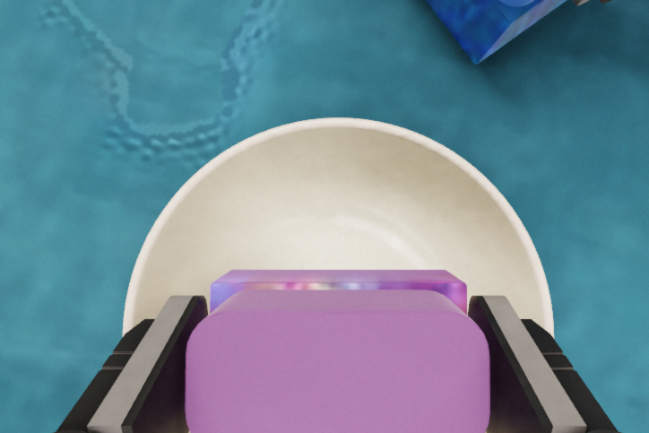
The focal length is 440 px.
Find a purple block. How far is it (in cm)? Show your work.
Position in the image: (307, 342)
Edge pixels: (185, 363), (489, 363)
Apparent size = 489 − 185 = 304 px
Physical size ≈ 5.8 cm
Depth = focal length × physical size ÷ apparent size = 440 × 5.8 ÷ 304 = 8.4 cm
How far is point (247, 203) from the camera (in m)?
0.15
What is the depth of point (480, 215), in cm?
13.5
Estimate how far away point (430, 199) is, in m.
0.15
